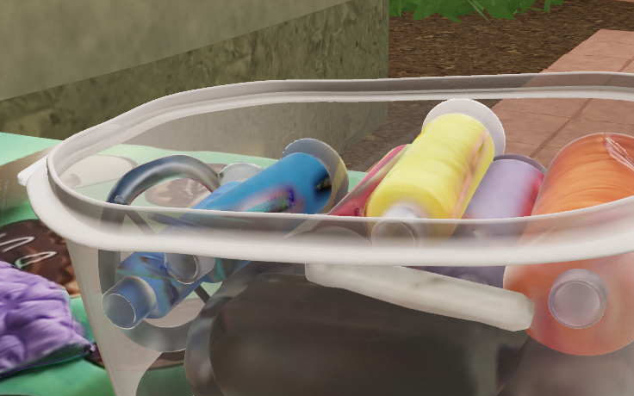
What's the z-distance of the point at [430, 185] from the camera in millimeters? Number only. 195
What's the z-distance of the yellow thread spool near [456, 155] from the camera in millimeters? Number only. 212
What's the z-distance of the point at [3, 276] from the camera in millimeters? Number only. 288
What's the z-distance of the point at [594, 145] from the camera in millimeters? Number only. 202
What's the z-distance of the point at [287, 152] from the camera in millimeters? Number only. 265
What's the z-distance of the point at [65, 336] from the camera in millimeters? Number only. 254
